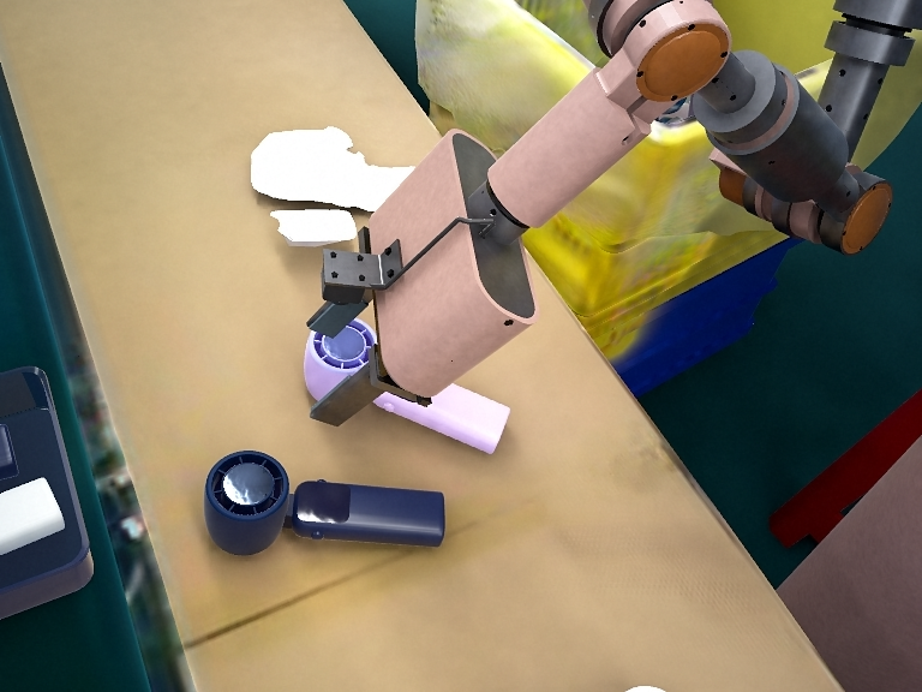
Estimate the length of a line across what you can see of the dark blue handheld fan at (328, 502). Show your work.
Physical size ≈ 16.1 cm
Opposite edges: (204, 502), (443, 502)
Apparent size = 443 - 204 = 239 px
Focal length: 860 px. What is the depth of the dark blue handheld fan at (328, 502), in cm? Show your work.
Distance from the camera = focal length × physical size / apparent size = 860 × 16.1 / 239 = 57.9 cm
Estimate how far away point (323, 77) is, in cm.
94.6
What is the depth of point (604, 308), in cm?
120.2
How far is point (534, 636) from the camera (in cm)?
57.5
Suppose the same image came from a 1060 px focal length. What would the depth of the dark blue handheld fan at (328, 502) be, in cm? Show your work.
Distance from the camera = focal length × physical size / apparent size = 1060 × 16.1 / 239 = 71.4 cm
